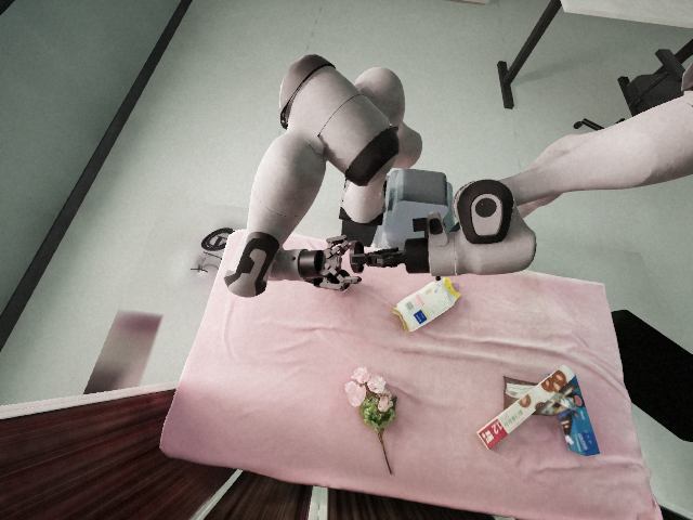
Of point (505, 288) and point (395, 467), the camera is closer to point (395, 467).
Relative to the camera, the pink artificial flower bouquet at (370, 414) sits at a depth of 76.1 cm.
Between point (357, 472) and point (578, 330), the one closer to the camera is point (357, 472).
